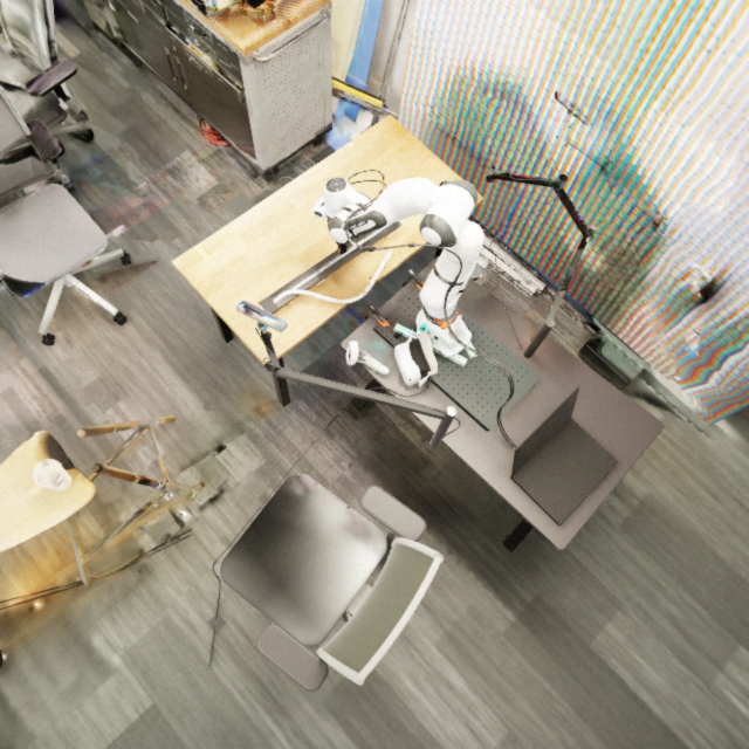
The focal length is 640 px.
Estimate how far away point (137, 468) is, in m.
2.99
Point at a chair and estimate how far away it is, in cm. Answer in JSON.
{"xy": [313, 562], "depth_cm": 233.2}
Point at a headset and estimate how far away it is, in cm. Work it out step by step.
Pixel: (416, 352)
Edges: (409, 336), (422, 383)
Apparent size = √((422 − 409)² + (383 − 336)²) = 49 px
Physical size ≈ 18.7 cm
Distance from the camera = focal length × physical size / apparent size = 640 × 18.7 / 49 = 244.2 cm
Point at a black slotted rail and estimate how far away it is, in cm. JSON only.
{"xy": [306, 281], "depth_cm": 252.3}
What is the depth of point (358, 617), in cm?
204.1
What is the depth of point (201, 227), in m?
3.49
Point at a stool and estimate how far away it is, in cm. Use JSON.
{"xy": [18, 510], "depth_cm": 218.2}
